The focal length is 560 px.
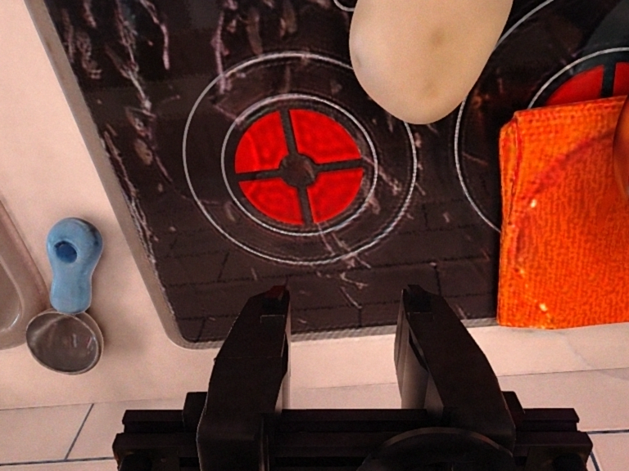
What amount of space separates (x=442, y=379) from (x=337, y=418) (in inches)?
0.94

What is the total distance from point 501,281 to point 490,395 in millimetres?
129

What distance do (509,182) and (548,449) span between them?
0.120 metres

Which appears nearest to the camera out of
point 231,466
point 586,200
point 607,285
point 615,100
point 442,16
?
point 231,466

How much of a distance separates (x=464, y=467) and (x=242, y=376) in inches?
1.89

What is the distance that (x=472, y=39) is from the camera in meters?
0.158

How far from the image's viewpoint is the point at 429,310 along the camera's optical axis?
142 millimetres

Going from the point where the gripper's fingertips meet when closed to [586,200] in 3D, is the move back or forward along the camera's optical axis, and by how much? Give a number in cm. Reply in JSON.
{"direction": "forward", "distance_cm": 5.4}

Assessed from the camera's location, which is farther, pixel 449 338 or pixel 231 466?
pixel 449 338

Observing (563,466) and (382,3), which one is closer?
(563,466)

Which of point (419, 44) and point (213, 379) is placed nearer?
point (213, 379)

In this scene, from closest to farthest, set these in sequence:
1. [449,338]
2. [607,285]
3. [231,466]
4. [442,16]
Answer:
1. [231,466]
2. [449,338]
3. [442,16]
4. [607,285]

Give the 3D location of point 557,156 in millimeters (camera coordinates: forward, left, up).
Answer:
(202, -88, 29)

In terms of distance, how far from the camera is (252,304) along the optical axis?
0.145 metres

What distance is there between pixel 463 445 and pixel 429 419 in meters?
0.018

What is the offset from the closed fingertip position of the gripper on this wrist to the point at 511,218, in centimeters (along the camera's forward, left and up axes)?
(5.9, -6.8, 3.0)

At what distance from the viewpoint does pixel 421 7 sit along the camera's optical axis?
0.151 metres

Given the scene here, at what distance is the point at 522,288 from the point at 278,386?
0.152m

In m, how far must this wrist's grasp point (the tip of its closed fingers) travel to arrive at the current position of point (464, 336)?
0.038

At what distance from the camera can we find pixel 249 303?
0.478 feet

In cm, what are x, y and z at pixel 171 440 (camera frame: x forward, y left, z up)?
(11.6, 2.9, -4.2)

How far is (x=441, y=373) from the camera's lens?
119mm

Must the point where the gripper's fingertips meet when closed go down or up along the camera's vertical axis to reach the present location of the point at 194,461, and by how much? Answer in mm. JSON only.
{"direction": "down", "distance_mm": 25}

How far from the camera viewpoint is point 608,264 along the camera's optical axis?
0.228 m

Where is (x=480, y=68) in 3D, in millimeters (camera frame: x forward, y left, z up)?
(168, -50, 50)

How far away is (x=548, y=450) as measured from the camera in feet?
0.376

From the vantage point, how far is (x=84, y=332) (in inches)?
11.03
